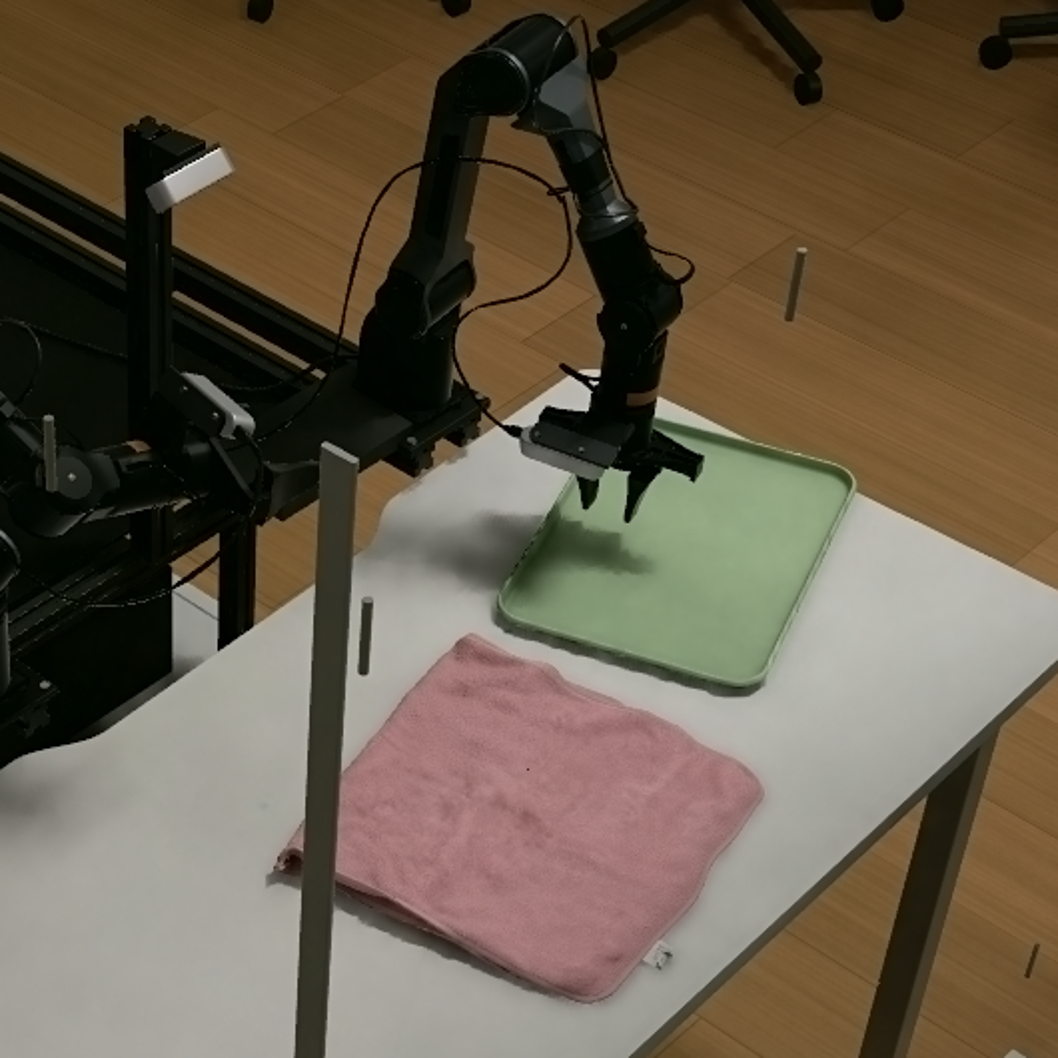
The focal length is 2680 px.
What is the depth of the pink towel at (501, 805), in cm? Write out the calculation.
Physical span ≈ 32.9 cm
Endpoints: (369, 742), (696, 899)
Span in pixels = √((696 − 369)² + (899 − 742)²) = 363 px
Depth = focal length × physical span ÷ span in pixels = 2680 × 32.9 ÷ 363 = 242.9 cm
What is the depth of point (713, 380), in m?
4.135
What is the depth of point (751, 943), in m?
2.258
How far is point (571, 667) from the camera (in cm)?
251.5
